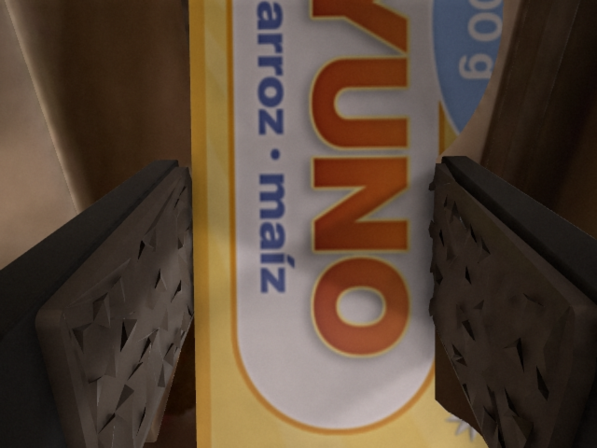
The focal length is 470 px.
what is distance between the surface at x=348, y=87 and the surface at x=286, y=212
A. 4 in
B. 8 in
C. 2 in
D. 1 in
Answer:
D.
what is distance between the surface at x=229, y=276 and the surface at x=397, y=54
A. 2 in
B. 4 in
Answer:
A.
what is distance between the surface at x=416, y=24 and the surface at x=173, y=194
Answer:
2 in
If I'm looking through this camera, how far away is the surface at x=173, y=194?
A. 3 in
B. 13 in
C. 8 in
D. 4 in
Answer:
A.
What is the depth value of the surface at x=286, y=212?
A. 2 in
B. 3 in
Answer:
B.
